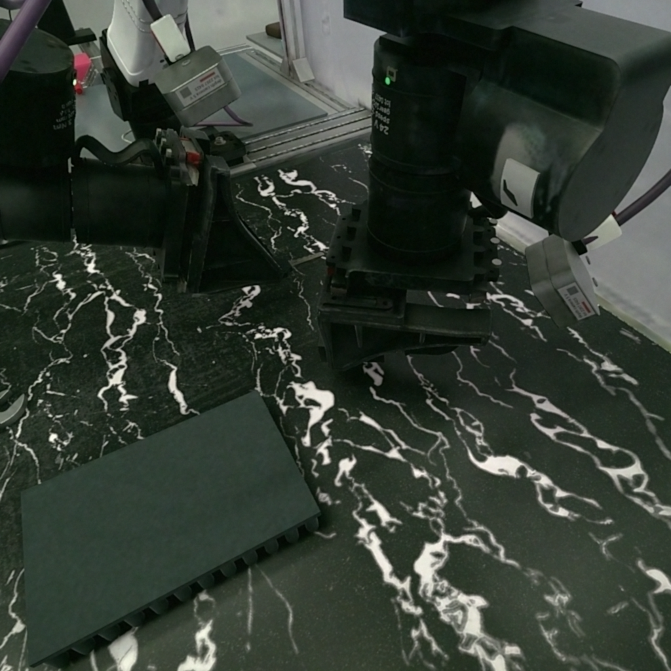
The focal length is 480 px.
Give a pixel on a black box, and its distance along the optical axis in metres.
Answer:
[192,476], 0.298 metres

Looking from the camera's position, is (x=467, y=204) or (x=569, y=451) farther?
(x=569, y=451)

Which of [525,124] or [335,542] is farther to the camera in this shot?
[335,542]

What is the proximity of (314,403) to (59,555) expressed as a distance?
0.182m

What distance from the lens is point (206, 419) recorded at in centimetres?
32.8

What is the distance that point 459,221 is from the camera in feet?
0.845

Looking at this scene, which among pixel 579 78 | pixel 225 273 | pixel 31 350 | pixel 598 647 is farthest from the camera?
pixel 31 350

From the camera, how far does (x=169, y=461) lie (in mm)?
307

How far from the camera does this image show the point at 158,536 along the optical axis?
0.897ft

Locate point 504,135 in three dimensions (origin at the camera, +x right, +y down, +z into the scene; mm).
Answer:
(62, -73, 175)

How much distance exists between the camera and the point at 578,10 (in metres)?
0.173

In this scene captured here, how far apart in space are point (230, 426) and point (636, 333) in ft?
1.077

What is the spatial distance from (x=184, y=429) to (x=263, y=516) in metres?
0.086

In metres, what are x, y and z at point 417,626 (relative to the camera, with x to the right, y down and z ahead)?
(0.043, 0.155, 0.254)

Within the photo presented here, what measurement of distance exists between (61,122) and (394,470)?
0.937 feet

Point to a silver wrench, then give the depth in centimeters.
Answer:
(21,406), 37.0 centimeters

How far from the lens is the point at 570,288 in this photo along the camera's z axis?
0.843ft

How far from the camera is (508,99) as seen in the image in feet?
0.573

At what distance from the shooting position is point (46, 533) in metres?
0.279
